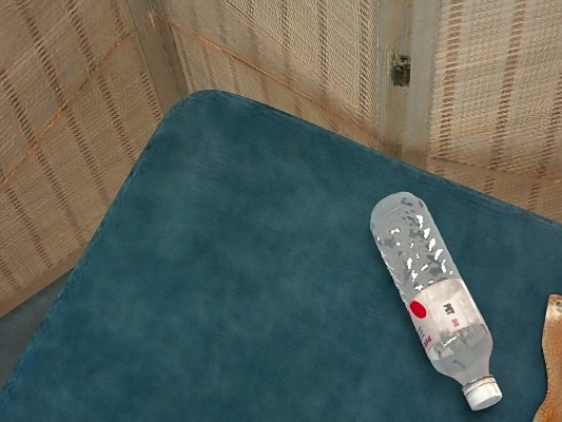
Find the distance between the clear plastic water bottle seen at [414, 259] and point [52, 194]. I need it in m. Tell me briefly.
=> Close to 0.84 meters.
Find the distance between point [499, 13] and point [101, 145]. I need it in m. Tell me briefly.
=> Close to 0.86 meters.
Find the distance between point [401, 79] and point [40, 267]. I need it in m. Tell me briefly.
=> Close to 0.96 meters.
